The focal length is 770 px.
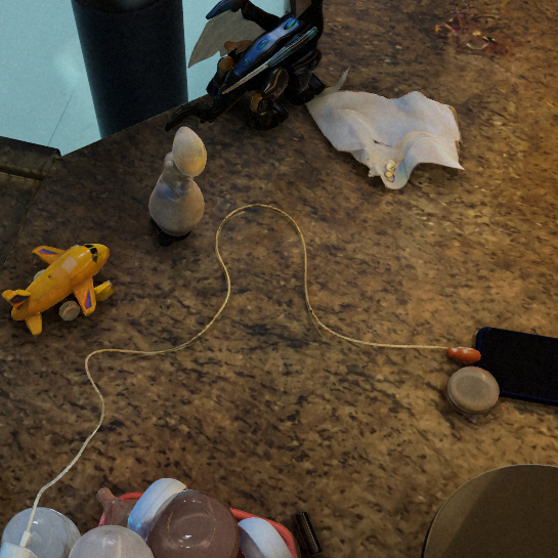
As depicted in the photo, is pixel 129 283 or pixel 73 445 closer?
pixel 73 445

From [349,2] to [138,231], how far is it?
455 mm

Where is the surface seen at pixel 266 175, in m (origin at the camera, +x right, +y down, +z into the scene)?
(-0.019, -0.124, 0.959)

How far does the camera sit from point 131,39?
1.226 metres

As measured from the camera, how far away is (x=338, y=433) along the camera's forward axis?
31.46 inches

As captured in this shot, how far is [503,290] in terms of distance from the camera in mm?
897

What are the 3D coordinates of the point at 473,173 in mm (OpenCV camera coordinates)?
(226, -122, 976)

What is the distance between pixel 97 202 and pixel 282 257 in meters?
0.235

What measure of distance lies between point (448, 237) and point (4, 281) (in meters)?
0.517

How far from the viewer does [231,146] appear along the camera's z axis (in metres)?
0.979

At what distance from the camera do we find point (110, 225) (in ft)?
2.989

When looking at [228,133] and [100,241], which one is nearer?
[100,241]

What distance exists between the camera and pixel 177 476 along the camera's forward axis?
30.07 inches

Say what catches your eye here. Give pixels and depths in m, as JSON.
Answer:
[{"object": "crumpled white paper", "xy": [354, 123], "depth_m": 0.963}, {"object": "black toy dragon", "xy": [262, 46], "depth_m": 0.929}]

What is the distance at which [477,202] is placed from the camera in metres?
0.955

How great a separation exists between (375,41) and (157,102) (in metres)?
0.441

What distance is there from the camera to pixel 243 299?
0.872 metres

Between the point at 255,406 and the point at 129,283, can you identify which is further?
the point at 129,283
